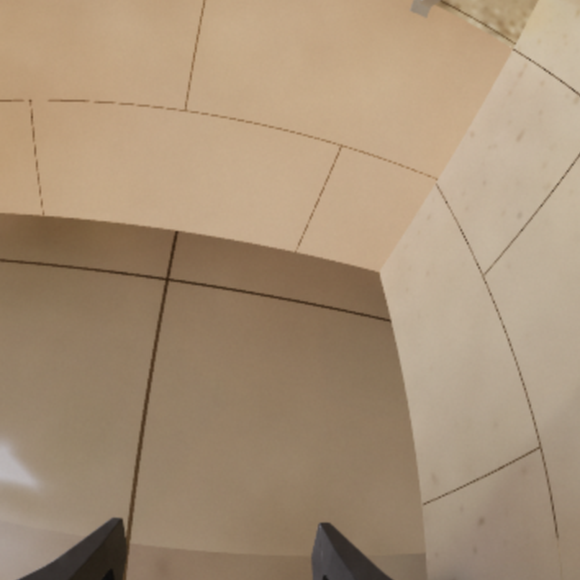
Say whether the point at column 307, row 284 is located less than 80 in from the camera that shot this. Yes
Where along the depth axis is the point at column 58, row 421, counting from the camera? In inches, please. 21.4 in
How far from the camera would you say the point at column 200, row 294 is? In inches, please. 31.8 in
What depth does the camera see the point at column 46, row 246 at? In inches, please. 30.4 in
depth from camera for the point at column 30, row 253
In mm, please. 747 mm
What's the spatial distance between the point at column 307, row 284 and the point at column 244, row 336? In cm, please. 22.0 cm
